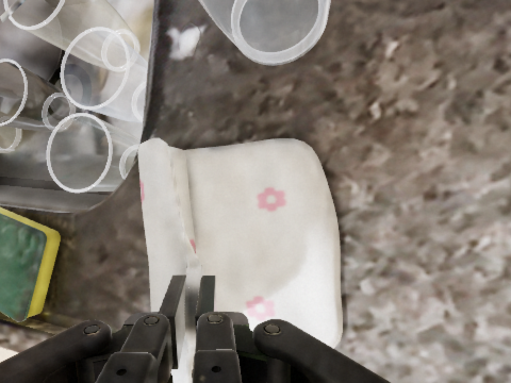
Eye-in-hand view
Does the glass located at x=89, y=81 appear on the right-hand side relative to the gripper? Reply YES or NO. NO
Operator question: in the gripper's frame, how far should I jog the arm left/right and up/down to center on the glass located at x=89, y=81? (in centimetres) 13.9 to the left and 13.2 up
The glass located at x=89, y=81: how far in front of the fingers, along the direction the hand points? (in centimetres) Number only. 24.7
